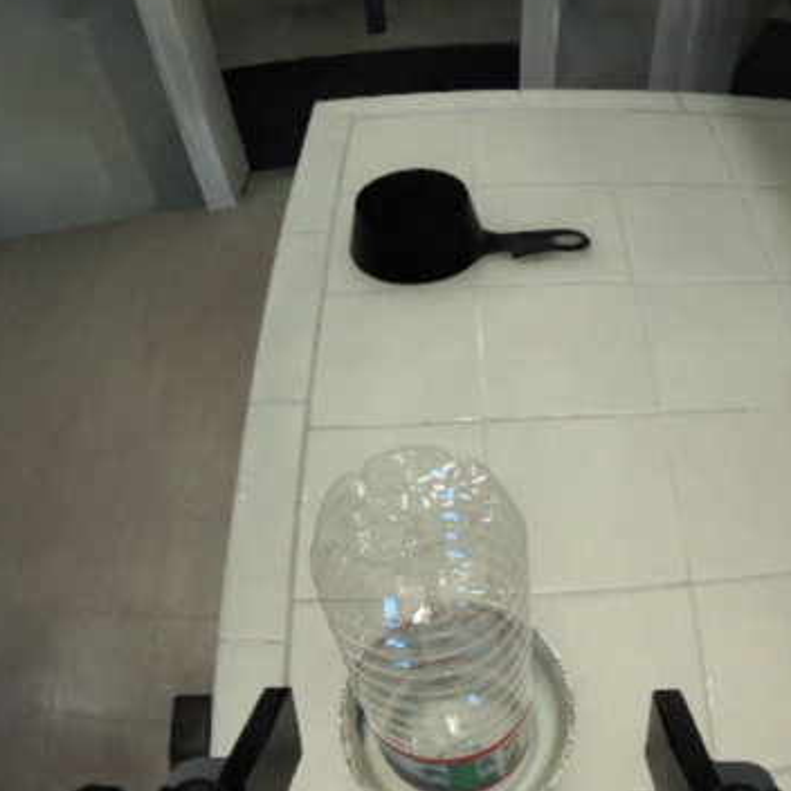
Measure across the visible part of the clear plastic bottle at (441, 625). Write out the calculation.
True span: about 5.8 cm
Edge pixels: (330, 627), (529, 624)
Apparent span = sqrt((529 - 330)^2 + (627 - 624)^2) = 199 px
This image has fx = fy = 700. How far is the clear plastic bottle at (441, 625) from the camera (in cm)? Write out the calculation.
Depth = focal length * true span / apparent span = 700 * 5.8 / 199 = 20.4 cm
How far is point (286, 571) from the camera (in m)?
0.378
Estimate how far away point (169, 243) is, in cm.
183.0
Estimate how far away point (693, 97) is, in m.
0.614
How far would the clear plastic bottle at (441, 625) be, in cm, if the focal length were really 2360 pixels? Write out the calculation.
Depth = focal length * true span / apparent span = 2360 * 5.8 / 199 = 68.8 cm
